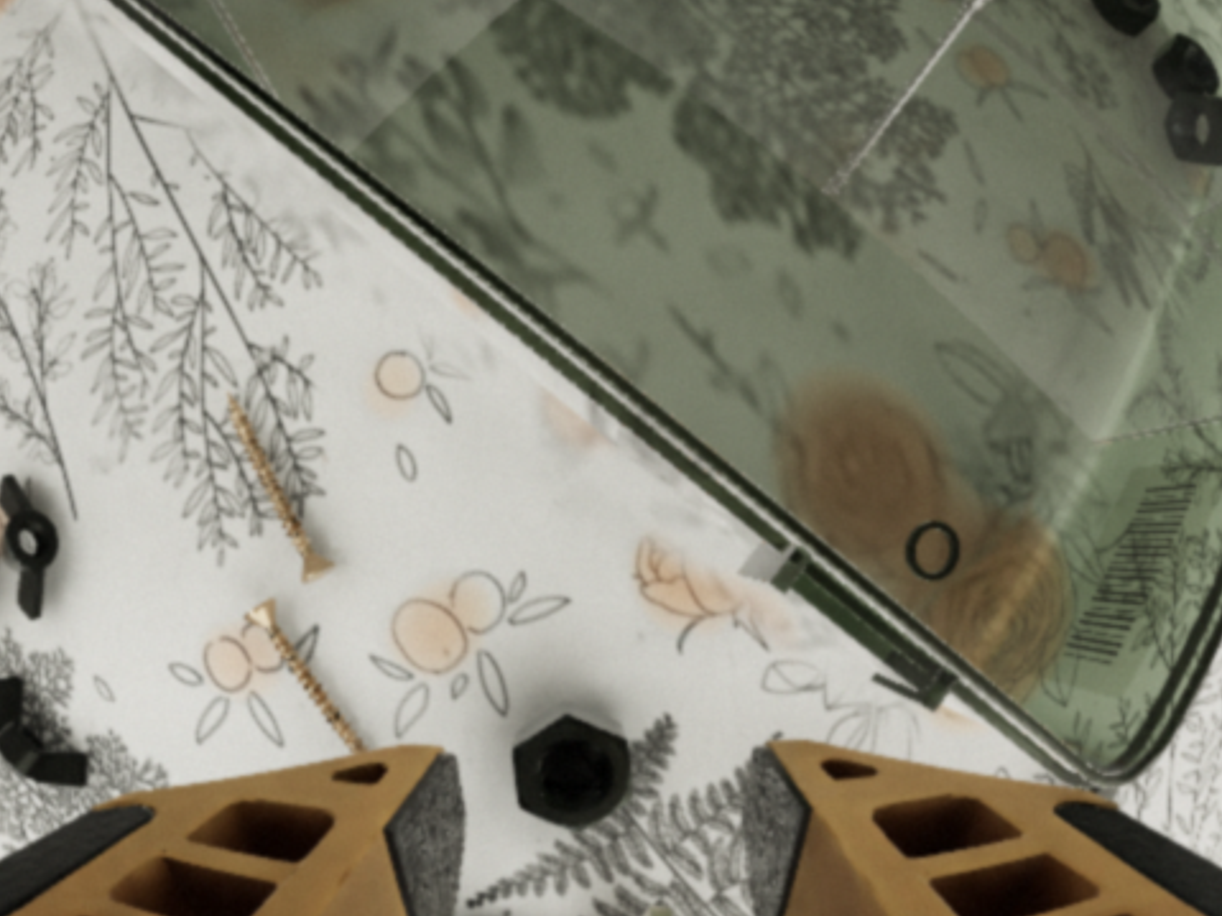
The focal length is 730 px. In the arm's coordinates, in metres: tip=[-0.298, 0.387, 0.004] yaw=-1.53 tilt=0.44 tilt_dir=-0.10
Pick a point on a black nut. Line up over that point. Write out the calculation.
Black nut: at (531, 753)
Where the gripper would land: (589, 727)
Gap right in the picture ≈ -0.009 m
Gap up in the picture ≈ -0.005 m
Picture right, in the arm's axes = (cos(yaw), sin(yaw)) = (cos(-1.53), sin(-1.53)) = (0.041, -0.999)
Picture up, in the arm's axes = (-sin(yaw), cos(yaw)) = (0.999, 0.041)
Move = gap right · picture right + gap up · picture up = -0.009 · (0.041, -0.999) + (-0.005) · (0.999, 0.041) = (-0.005, 0.009) m
New position = tip + move = (-0.298, 0.387) + (-0.005, 0.009) = (-0.303, 0.396) m
Length of the move = √((-0.005)² + 0.009²) = 0.010 m
Lined up already (within 0.02 m)? 0.010 < 0.02, so yes
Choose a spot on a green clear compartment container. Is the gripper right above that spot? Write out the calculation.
Green clear compartment container: at (820, 108)
Where the gripper would land: (589, 727)
Gap right in the picture ≈ 0.035 m
Gap up in the picture ≈ 0.095 m
Picture right, in the arm's axes = (cos(yaw), sin(yaw)) = (cos(-1.53), sin(-1.53)) = (0.041, -0.999)
Picture up, in the arm's axes = (-sin(yaw), cos(yaw)) = (0.999, 0.041)
Move = gap right · picture right + gap up · picture up = 0.035 · (0.041, -0.999) + 0.095 · (0.999, 0.041) = (0.096, -0.031) m
New position = tip + move = (-0.298, 0.387) + (0.096, -0.031) = (-0.202, 0.356) m
Length of the move = √(0.096² + (-0.031)²) = 0.101 m
Lined up (within 0.02 m)? 0.101 ≥ 0.02, so no
